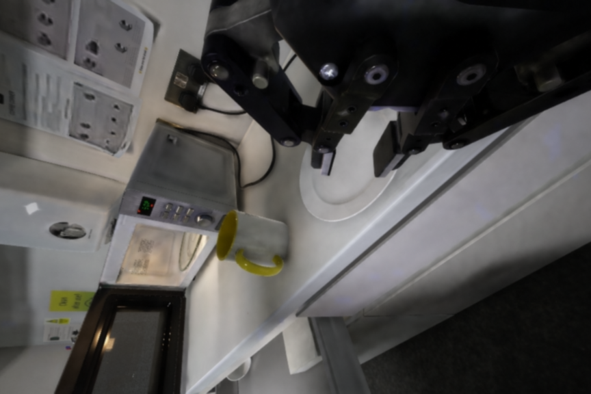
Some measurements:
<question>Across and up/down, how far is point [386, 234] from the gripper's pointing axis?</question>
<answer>3.2 inches right and 1.2 inches down</answer>
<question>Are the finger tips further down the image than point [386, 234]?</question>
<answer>no</answer>
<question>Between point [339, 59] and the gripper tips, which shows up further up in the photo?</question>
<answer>point [339, 59]</answer>
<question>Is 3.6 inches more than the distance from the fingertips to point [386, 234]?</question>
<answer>no</answer>
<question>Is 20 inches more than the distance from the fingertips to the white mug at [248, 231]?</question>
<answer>yes</answer>
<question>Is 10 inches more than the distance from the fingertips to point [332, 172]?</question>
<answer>yes</answer>
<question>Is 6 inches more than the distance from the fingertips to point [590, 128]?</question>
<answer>no</answer>
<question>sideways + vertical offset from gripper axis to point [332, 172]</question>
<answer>0.3 inches right and 2.4 inches up</answer>
